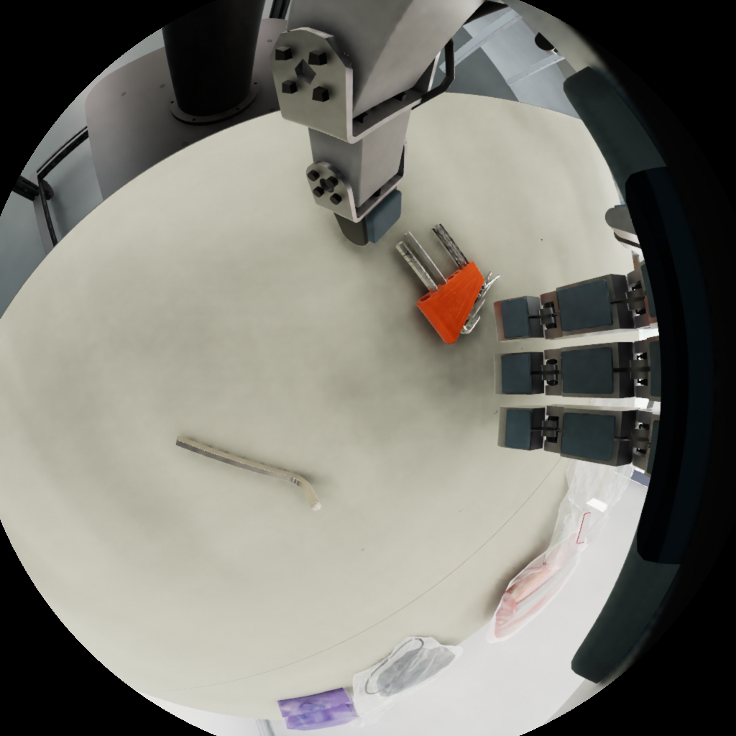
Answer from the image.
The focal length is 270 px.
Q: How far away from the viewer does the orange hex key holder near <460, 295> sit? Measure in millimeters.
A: about 148 mm
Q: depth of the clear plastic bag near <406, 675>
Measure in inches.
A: about 8.4 in
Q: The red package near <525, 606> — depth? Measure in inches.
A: about 9.1 in
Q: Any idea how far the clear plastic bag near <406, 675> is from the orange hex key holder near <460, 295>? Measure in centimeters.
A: about 49.5 cm
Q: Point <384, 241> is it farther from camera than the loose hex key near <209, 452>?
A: yes
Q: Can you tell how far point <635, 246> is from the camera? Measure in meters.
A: about 0.117 m
